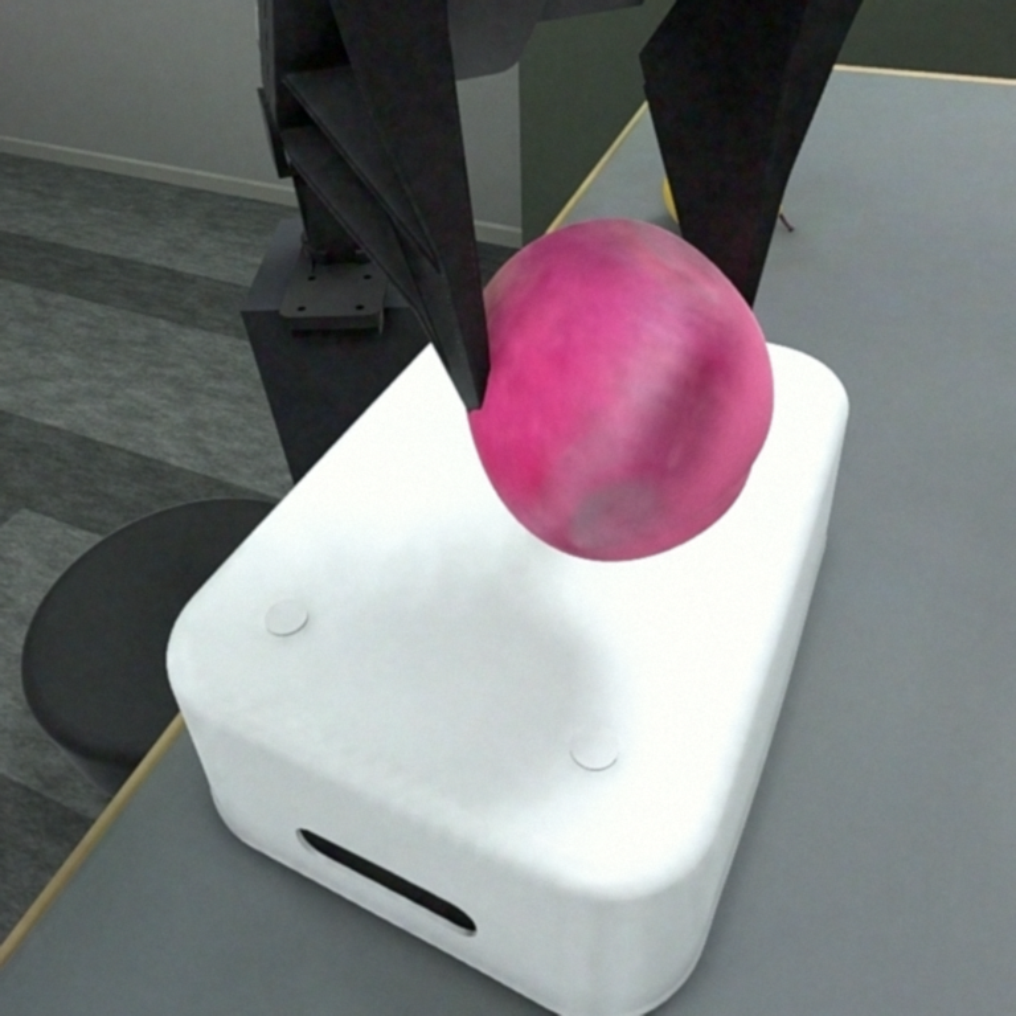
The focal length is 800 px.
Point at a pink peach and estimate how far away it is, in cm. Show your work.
Position in the image: (617, 472)
Edge pixels: (598, 560), (646, 223)
Size in the image = √((646 − 598)² + (560 − 223)²) = 340 px
Physical size ≈ 7.3 cm
Distance from the camera = focal length × physical size / size in the image = 800 × 7.3 / 340 = 17.2 cm
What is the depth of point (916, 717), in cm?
33.4
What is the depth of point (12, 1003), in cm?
27.1
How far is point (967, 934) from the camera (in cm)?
27.6
